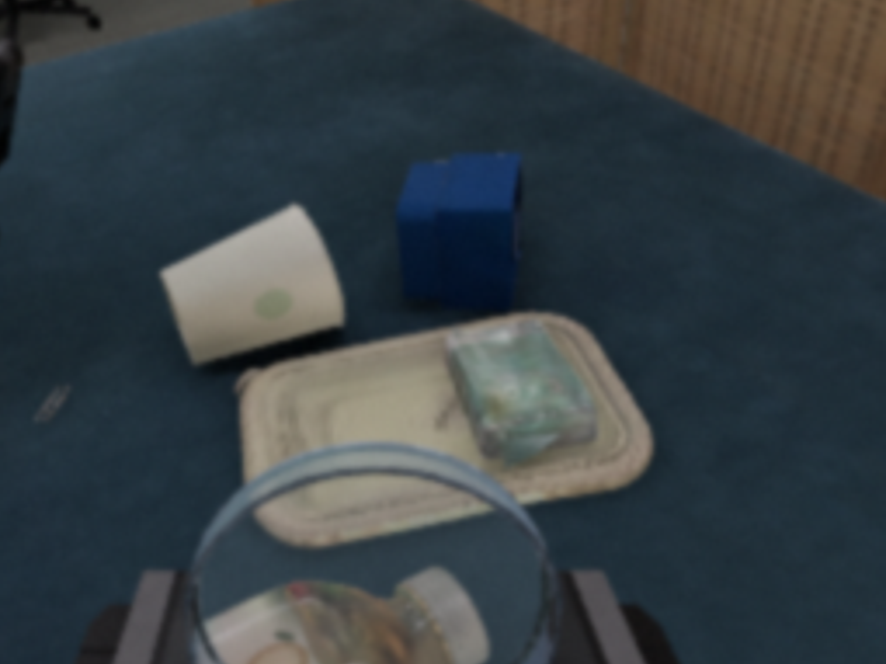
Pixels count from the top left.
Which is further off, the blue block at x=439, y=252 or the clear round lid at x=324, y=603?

The more distant is the blue block.

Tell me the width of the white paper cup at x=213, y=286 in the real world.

It measures about 58 mm.

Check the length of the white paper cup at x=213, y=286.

Estimated 83 mm.

